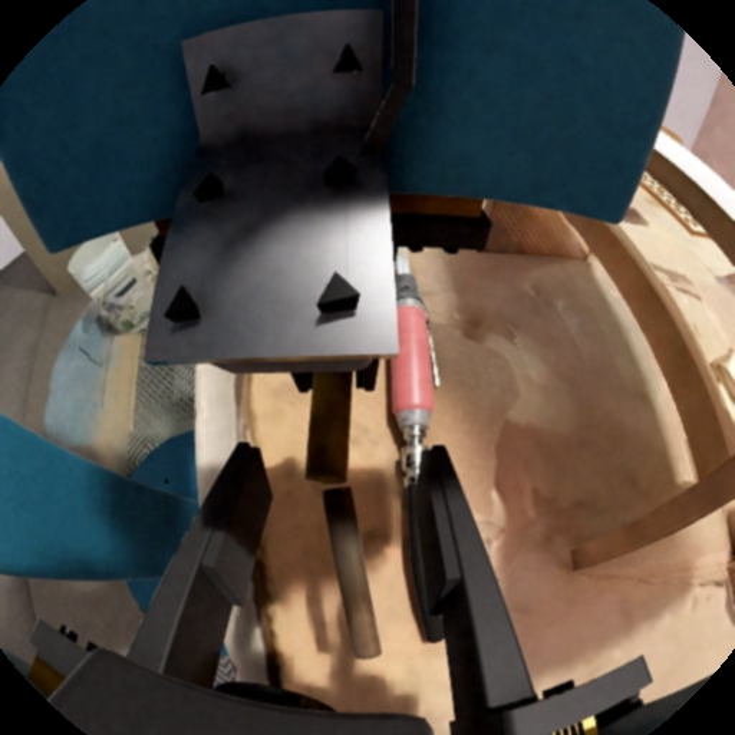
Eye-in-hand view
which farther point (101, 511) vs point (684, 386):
Point (101, 511).
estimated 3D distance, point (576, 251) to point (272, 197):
38.7 cm.
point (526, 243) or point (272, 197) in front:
Point (272, 197).
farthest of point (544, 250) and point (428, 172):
Point (544, 250).
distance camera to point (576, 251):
30.0 cm.
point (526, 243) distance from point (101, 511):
55.6 cm.
